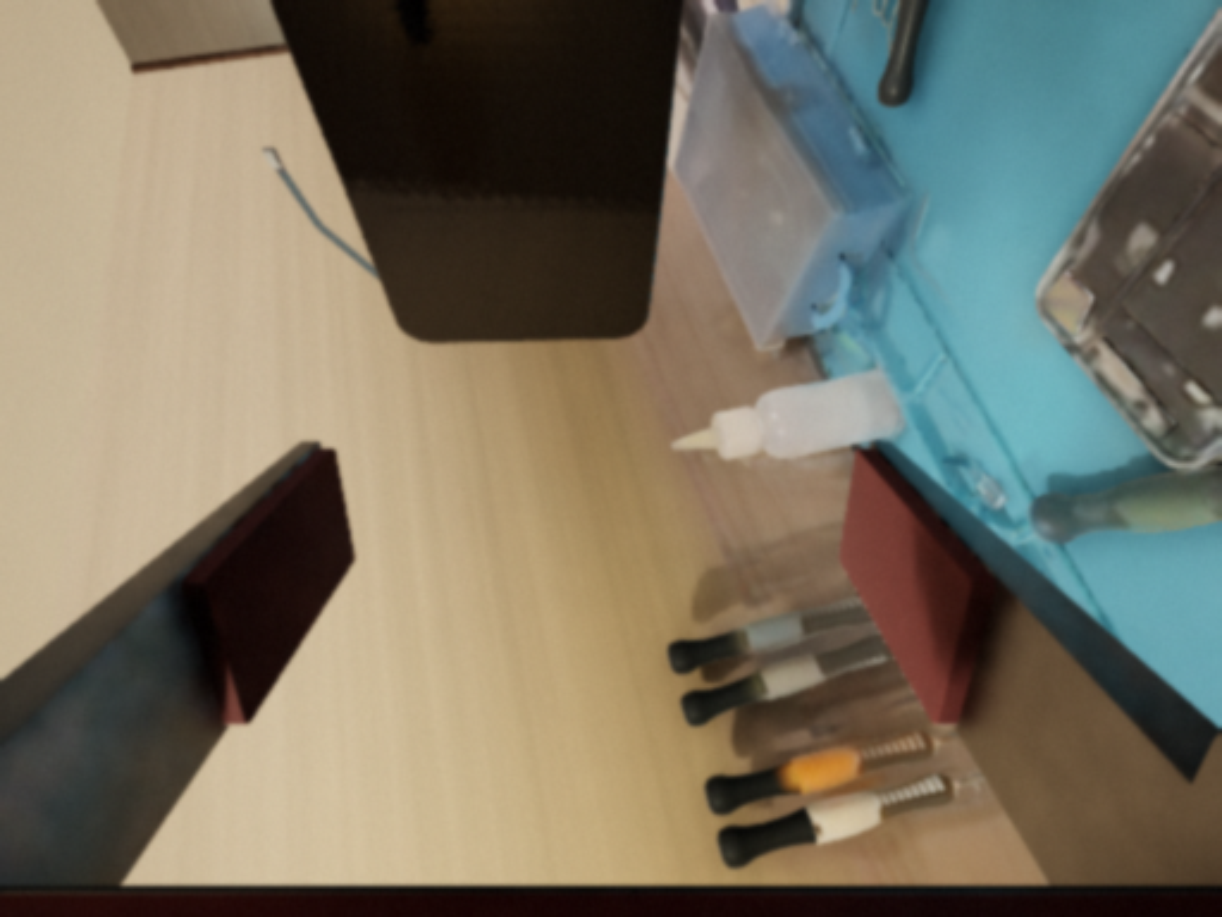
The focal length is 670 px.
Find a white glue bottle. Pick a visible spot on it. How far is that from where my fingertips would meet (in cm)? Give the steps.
Where the fingertips would meet: at (596, 505), depth ≈ 12.2 cm
White glue bottle: at (807, 407), depth ≈ 33.7 cm
Ahead = object depth - fingertip depth = 33.7 - 12.2 = 21.5 cm
Right of the fingertips ≈ 10.2 cm
Down from the fingertips ≈ -3.5 cm
Straight-line distance = √(ahead² + right² + down²) = √(21.5² + 10.2² + (-3.5)²) = 24.1 cm
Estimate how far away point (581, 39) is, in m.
0.132
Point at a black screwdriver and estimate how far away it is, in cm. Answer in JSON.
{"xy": [900, 70], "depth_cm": 27.2}
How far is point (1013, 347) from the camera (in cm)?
25.7
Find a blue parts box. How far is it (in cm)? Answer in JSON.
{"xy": [862, 192], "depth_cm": 30.1}
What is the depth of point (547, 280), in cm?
18.8
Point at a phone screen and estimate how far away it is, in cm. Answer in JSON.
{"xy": [459, 125], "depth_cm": 14.6}
